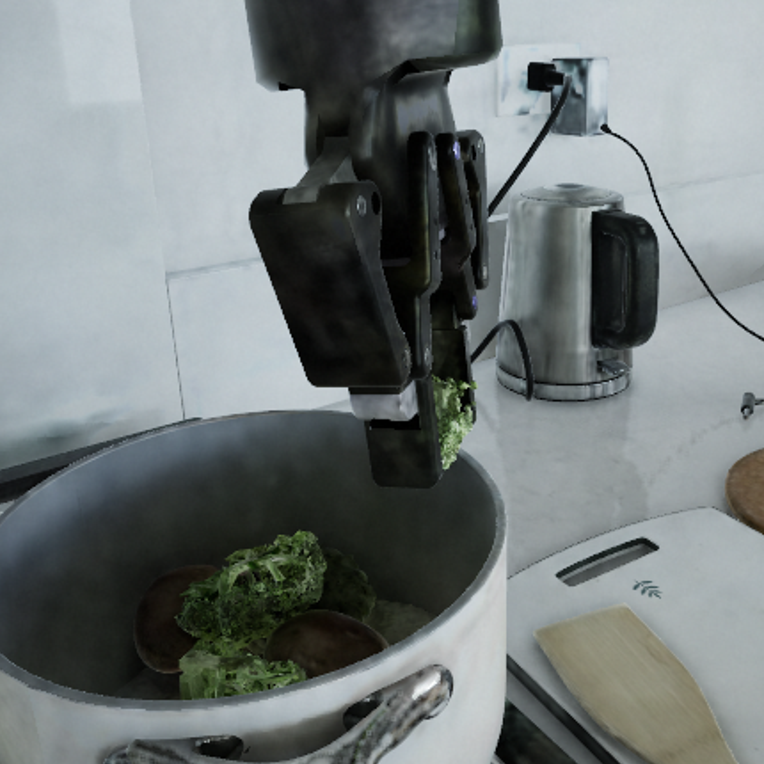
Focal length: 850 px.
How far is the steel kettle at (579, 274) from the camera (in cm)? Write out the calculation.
Actual size: about 18.9 cm
Endpoints: (579, 184), (579, 385)
Apparent size = 385 - 184 = 201 px
Depth = focal length * actual size / apparent size = 850 * 18.9 / 201 = 79.9 cm
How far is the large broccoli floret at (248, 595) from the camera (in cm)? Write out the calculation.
Actual size: about 6.3 cm
Endpoints: (190, 632), (321, 550)
Apparent size = sqrt((321 - 190)^2 + (632 - 550)^2) = 155 px
Depth = focal length * actual size / apparent size = 850 * 6.3 / 155 = 34.5 cm
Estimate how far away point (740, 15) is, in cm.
106.6
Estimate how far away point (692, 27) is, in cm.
102.3
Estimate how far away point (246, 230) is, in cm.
76.3
